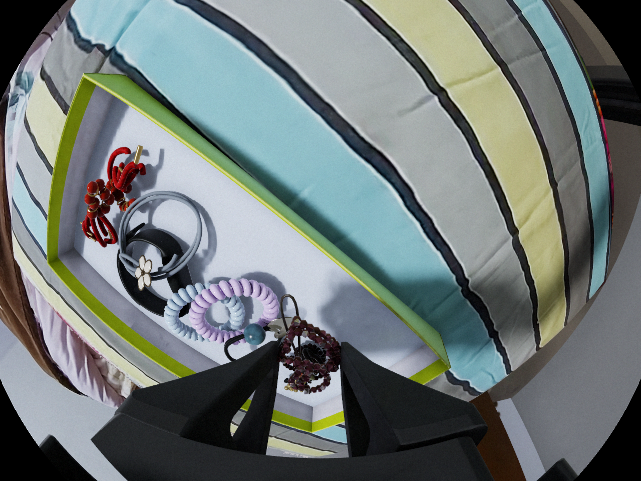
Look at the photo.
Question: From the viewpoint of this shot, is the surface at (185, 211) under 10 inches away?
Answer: Yes

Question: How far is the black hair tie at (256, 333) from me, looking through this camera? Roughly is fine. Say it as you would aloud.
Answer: Five inches

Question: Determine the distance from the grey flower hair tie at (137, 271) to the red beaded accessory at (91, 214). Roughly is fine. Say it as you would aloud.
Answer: Two inches

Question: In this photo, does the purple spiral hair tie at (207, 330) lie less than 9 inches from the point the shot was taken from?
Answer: Yes

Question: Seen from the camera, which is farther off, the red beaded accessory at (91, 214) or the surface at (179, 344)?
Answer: The surface at (179, 344)

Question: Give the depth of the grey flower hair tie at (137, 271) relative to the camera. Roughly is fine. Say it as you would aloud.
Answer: Four inches

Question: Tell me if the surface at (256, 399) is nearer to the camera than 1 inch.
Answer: No

